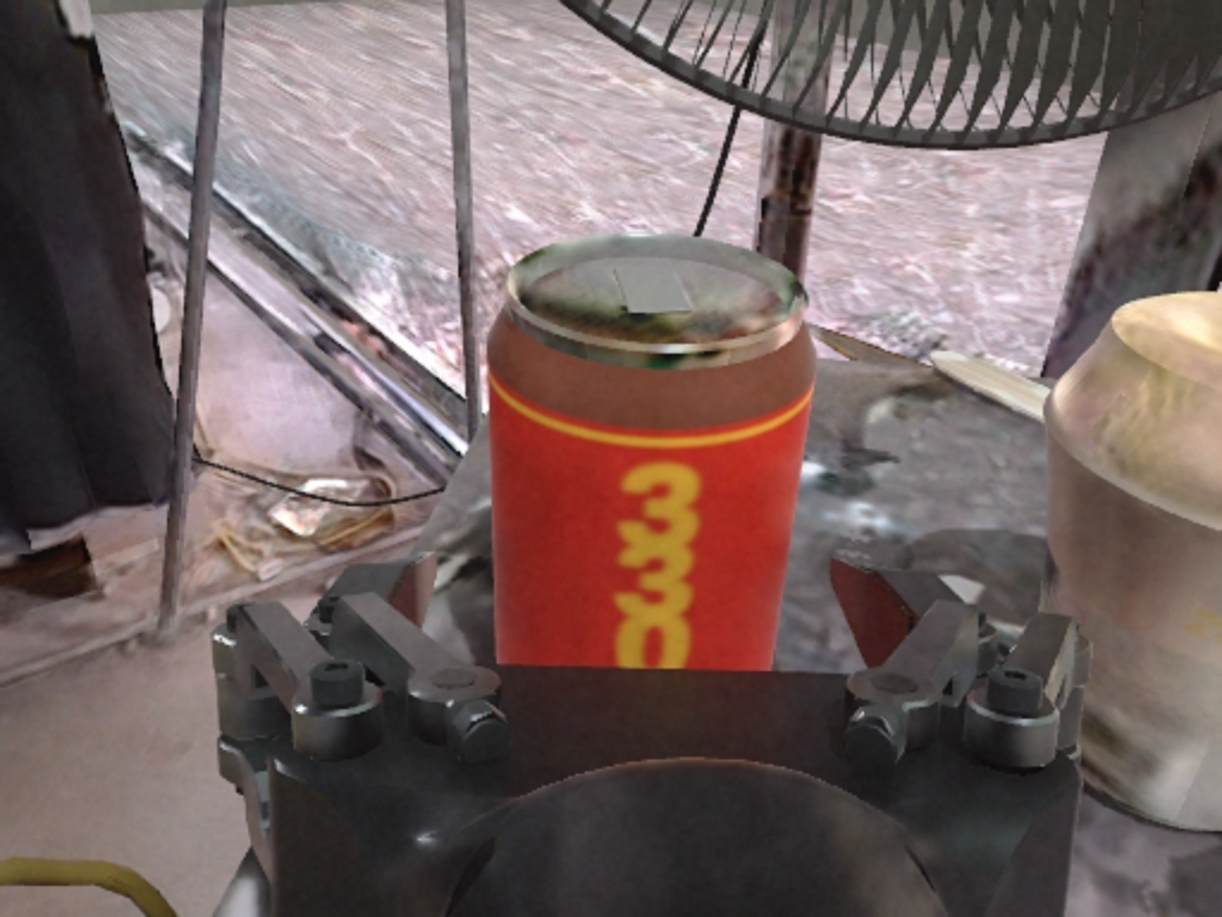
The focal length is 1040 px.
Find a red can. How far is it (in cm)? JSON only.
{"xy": [674, 428], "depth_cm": 18.1}
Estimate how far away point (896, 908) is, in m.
0.077
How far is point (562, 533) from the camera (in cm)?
19.8
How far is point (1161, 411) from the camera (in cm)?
18.8
